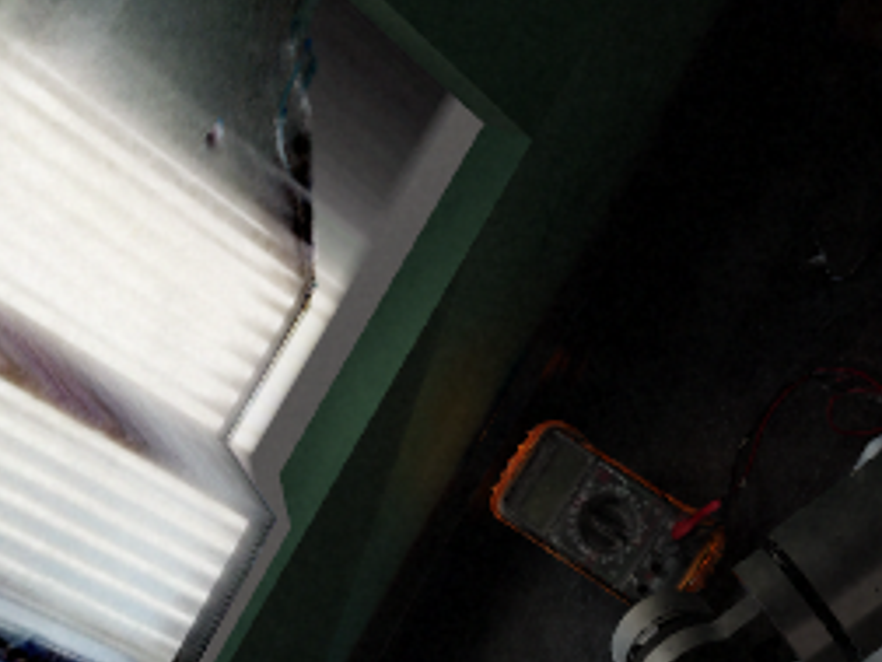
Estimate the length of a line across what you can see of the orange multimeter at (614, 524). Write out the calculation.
Real size ≈ 17.7 cm
Endpoints: (514, 458), (703, 584)
Size in pixels = √((703 − 514)² + (584 − 458)²) = 227 px
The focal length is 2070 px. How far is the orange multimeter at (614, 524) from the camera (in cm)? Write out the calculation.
Distance = focal length × real size ÷ size in pixels = 2070 × 17.7 ÷ 227 = 161.4 cm
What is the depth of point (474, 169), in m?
1.67
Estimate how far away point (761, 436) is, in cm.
166.8
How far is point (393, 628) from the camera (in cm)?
168.5
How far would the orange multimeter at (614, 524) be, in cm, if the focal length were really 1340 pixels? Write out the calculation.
Distance = focal length × real size ÷ size in pixels = 1340 × 17.7 ÷ 227 = 104.5 cm
